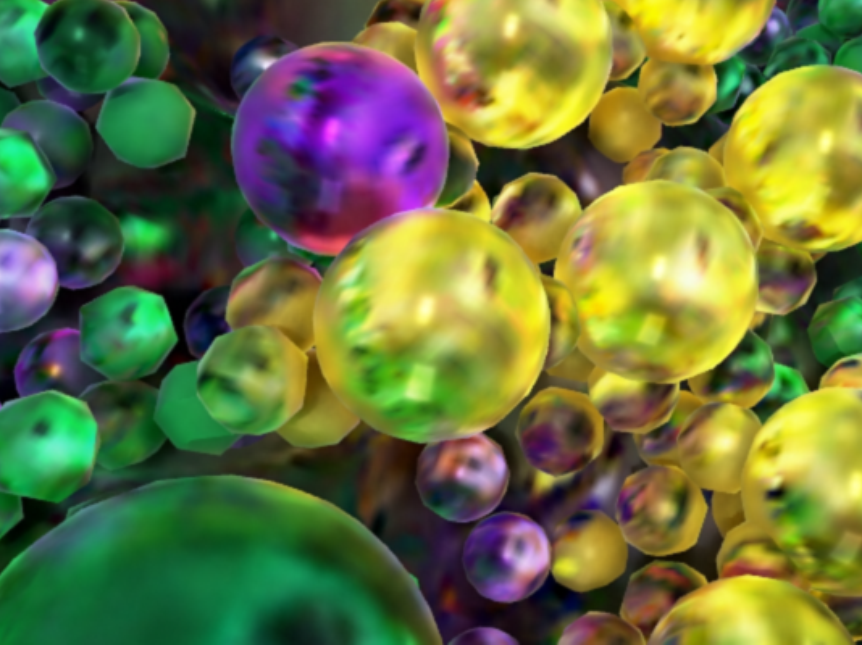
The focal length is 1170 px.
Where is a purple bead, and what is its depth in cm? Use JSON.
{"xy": [294, 163], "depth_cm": 15.0}
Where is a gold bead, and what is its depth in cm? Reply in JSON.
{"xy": [827, 474], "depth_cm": 15.5}
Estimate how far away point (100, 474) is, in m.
0.168
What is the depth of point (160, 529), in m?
0.106
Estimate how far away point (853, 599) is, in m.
0.162
